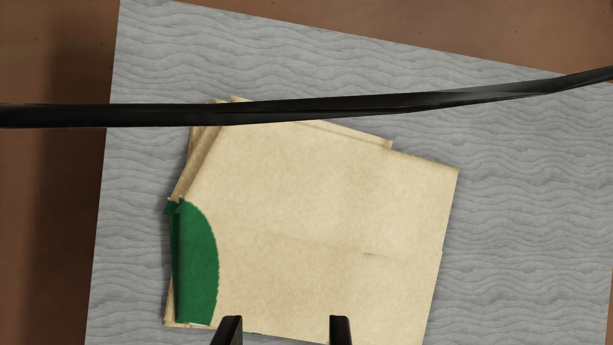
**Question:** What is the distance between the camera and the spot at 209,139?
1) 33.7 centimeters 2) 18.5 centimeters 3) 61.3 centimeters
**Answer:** 1

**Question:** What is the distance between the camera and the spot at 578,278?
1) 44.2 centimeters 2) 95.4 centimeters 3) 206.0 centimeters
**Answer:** 1

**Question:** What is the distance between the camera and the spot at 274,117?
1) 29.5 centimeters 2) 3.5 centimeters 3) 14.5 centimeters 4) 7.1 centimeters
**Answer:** 3

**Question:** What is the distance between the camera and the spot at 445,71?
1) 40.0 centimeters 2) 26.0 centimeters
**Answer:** 1

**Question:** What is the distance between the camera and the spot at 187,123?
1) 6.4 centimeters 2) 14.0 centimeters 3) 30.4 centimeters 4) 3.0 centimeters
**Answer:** 2

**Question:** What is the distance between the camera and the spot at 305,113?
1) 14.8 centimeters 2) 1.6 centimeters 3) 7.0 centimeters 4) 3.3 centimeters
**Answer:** 1

